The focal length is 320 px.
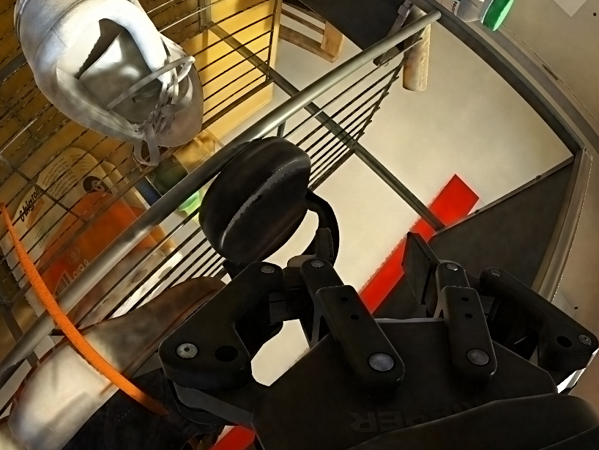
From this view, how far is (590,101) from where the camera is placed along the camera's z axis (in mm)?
1170

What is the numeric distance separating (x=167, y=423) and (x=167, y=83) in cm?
24.1

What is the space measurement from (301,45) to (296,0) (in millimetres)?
228

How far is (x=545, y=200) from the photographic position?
0.242 metres

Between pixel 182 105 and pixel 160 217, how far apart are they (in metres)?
0.129

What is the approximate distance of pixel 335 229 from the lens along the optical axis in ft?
0.960

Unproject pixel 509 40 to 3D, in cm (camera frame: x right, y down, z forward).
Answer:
(117.4, -102.9, 134.4)

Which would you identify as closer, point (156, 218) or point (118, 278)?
point (156, 218)

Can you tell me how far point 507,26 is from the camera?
1.283 metres

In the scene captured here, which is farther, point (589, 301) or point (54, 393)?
point (589, 301)

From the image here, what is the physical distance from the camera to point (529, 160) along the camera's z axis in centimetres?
120.5

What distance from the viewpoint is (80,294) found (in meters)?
0.136

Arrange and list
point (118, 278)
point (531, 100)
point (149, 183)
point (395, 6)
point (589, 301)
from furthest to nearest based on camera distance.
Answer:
1. point (589, 301)
2. point (149, 183)
3. point (118, 278)
4. point (395, 6)
5. point (531, 100)

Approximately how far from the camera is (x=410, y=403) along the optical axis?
0.064m

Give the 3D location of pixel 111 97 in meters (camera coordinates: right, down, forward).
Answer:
(-0.166, -0.107, 0.236)

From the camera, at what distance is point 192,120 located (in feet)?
1.177

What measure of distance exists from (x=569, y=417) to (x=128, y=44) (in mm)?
293
